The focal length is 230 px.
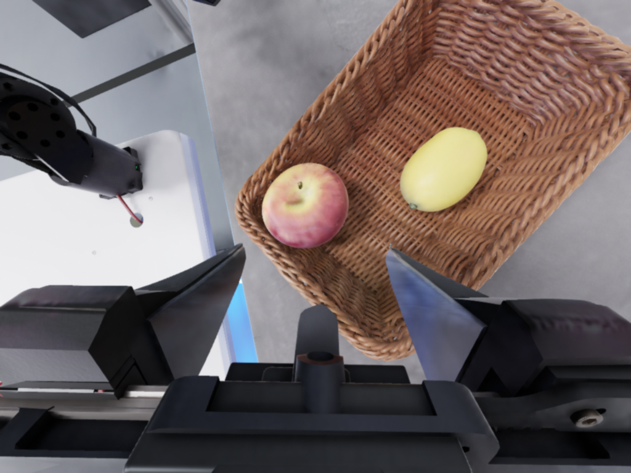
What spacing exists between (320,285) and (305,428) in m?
0.163

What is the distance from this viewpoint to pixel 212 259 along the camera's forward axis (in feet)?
0.360

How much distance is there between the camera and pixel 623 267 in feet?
0.677

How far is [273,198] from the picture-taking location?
18.1 centimetres

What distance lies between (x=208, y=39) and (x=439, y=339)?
0.397 meters

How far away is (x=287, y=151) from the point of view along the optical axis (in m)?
0.197

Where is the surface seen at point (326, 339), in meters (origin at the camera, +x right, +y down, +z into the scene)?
(0.003, 0.029, 0.063)

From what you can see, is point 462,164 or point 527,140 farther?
point 527,140

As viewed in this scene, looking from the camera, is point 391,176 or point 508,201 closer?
point 508,201

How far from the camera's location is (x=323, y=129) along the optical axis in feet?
0.691

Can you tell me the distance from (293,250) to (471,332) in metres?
0.153

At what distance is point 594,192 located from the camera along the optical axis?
21.2cm

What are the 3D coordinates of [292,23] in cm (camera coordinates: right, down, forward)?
(-2.8, -25.4, 26.9)

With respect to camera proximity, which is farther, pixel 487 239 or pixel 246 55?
pixel 246 55

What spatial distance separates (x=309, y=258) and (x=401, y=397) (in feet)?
0.565

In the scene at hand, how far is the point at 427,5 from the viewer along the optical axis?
0.646 feet

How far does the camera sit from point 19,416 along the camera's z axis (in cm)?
5.4
